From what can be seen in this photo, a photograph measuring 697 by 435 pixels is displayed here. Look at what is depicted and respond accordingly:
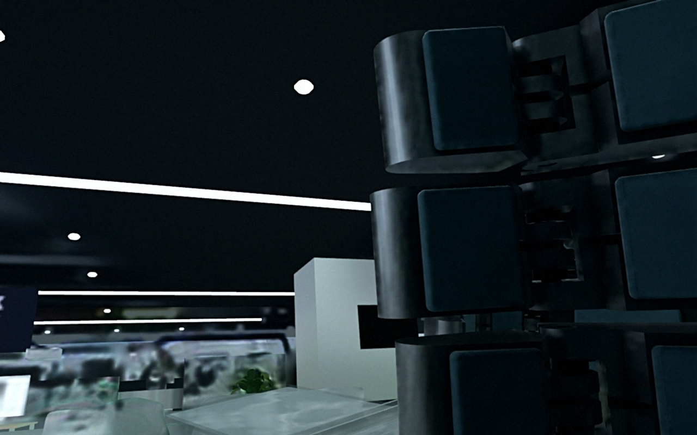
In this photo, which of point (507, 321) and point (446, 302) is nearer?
point (446, 302)

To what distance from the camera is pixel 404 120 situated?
0.291ft

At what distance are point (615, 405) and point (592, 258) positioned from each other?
0.028m

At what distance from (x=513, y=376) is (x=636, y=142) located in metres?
0.047

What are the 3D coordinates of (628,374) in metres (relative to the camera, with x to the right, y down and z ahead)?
(0.051, 0.028, 0.087)

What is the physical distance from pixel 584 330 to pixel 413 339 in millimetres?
32

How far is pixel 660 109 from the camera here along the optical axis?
0.083 m

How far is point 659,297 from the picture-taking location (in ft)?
0.273

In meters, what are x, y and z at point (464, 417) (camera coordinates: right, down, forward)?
(0.019, 0.033, 0.079)

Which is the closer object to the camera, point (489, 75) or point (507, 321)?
point (489, 75)

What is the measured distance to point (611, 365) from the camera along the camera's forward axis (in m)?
0.089

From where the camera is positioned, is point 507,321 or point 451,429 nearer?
point 451,429

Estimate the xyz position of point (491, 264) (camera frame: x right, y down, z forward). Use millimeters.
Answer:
(26, 8, 87)

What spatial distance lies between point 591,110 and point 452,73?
1.18 inches

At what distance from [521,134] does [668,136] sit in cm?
2.4

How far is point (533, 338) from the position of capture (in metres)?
0.088

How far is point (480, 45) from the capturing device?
0.287 feet

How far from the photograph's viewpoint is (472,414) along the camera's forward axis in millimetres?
79

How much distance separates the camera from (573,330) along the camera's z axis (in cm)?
9.2

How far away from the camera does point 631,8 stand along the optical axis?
0.281 ft
